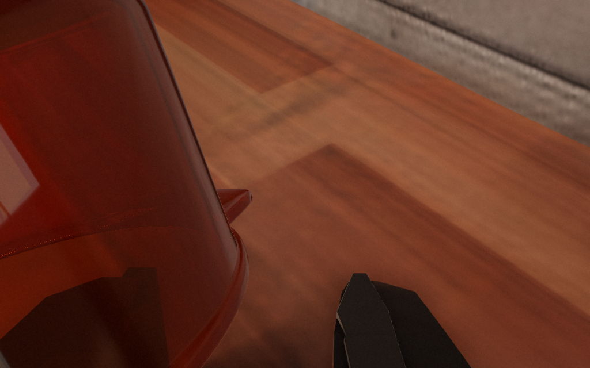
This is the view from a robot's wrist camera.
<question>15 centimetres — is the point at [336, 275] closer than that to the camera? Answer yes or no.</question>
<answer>yes</answer>
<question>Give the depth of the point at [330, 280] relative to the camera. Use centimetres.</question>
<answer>10.5 centimetres</answer>
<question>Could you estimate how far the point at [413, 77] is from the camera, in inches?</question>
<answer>6.5 inches</answer>
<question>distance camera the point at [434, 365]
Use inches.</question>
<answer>2.4 inches</answer>
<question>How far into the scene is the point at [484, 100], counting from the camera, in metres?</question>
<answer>0.155 metres</answer>
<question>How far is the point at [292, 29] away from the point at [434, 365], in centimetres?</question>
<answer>15.0 centimetres</answer>
